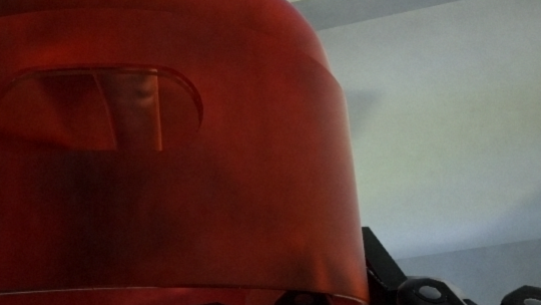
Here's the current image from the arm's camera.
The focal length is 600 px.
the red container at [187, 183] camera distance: 9.9 centimeters
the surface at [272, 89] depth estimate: 11.6 centimeters
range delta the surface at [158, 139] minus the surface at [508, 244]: -26.8 centimeters
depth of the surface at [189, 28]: 11.0 centimeters
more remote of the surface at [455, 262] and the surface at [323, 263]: the surface at [455, 262]
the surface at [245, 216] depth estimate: 10.3 centimeters
